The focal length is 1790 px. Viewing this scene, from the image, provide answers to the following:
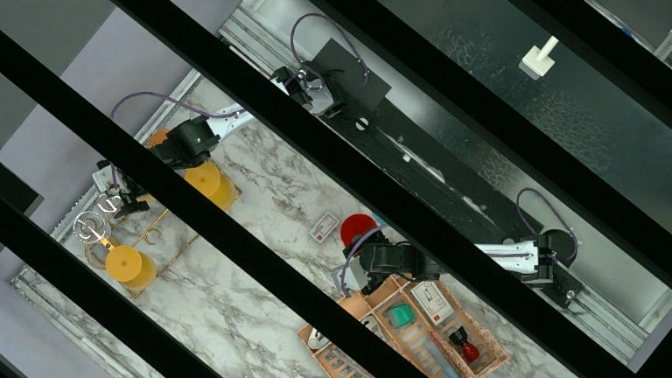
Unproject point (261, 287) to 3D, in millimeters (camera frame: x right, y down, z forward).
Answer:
(-169, 222, 4027)

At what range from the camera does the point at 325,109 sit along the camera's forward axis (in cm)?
393.2

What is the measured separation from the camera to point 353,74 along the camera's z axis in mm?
4072

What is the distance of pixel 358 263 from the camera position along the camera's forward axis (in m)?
3.61

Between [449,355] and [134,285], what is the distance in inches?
28.83

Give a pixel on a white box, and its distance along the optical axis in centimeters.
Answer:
(434,306), 397.1 centimeters

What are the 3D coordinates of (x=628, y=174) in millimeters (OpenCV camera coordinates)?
(662, -33, 4042)

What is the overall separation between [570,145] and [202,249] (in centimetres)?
86.5

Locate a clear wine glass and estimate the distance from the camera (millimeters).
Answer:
(89,226), 3707 millimeters

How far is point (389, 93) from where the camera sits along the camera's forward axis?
4068 millimetres

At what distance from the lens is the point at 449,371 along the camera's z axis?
13.078 ft

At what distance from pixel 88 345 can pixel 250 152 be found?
0.57m

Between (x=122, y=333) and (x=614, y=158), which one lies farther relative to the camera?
(x=614, y=158)

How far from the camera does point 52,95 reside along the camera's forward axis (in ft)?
6.38

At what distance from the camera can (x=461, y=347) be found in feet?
13.06

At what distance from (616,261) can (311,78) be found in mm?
804

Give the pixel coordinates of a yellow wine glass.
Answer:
(121, 262)

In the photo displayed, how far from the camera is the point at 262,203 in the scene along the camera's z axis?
13.278 feet
